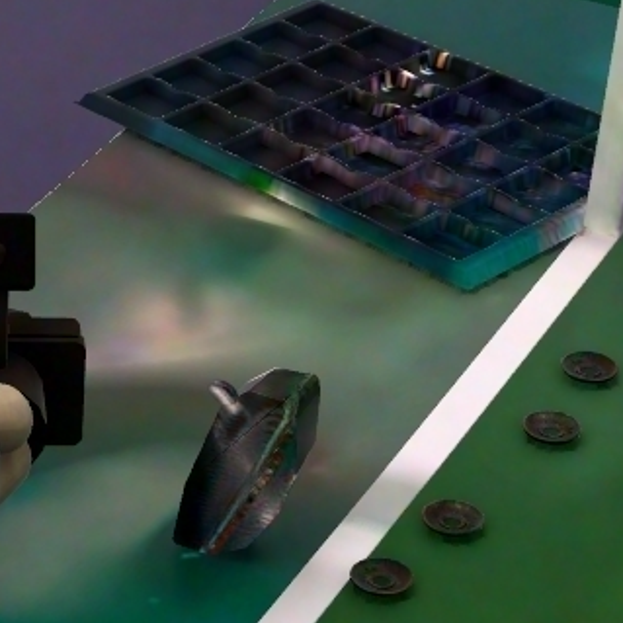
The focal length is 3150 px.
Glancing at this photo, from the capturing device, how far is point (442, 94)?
2593mm

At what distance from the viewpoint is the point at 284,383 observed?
6.411 feet

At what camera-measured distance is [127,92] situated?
2.560 metres

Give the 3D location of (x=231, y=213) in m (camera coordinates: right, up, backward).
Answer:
(-0.061, 0.075, -2.409)

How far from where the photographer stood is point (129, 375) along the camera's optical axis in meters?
2.190

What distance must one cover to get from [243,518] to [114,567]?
8.7 centimetres

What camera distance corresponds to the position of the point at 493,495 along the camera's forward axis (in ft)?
6.865

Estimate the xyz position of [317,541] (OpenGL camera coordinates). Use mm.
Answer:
(4, -149, -2027)

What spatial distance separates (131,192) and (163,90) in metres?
0.163

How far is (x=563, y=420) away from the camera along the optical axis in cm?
217.3

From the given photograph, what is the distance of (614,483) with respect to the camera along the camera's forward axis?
2.116 m

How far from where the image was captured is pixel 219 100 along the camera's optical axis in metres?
2.554

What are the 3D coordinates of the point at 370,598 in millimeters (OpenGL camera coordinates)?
(37, -181, -1978)

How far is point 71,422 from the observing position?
69.00 inches

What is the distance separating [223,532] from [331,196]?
0.509 meters

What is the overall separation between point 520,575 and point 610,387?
25.3cm

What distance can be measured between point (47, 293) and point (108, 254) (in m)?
0.076
